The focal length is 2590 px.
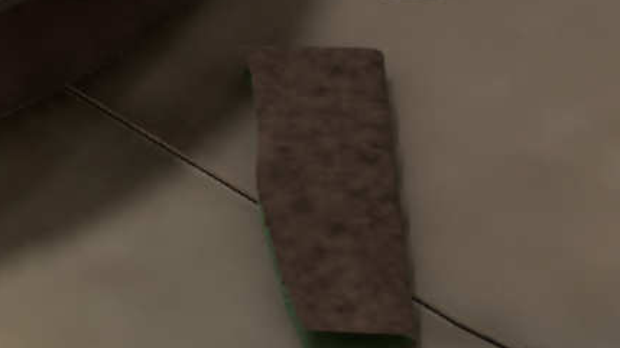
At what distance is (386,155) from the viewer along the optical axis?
352 millimetres

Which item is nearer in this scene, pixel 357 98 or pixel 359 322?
pixel 359 322

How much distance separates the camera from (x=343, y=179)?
347mm

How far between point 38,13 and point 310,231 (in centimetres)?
5.1

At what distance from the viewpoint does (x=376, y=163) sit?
35.0 centimetres

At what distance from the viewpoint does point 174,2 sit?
37.7 cm

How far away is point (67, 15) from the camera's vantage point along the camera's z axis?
0.361 meters

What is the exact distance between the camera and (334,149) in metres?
0.352

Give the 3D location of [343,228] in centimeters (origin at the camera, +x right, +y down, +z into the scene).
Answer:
(0.4, 0.7, 34.0)

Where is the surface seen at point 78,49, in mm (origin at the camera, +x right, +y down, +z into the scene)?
(-33, -18, 366)

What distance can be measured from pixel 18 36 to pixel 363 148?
0.050 metres

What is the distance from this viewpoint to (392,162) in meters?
0.352

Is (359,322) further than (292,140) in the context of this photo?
No

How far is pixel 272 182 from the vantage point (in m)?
0.346

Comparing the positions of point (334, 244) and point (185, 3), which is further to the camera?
point (185, 3)
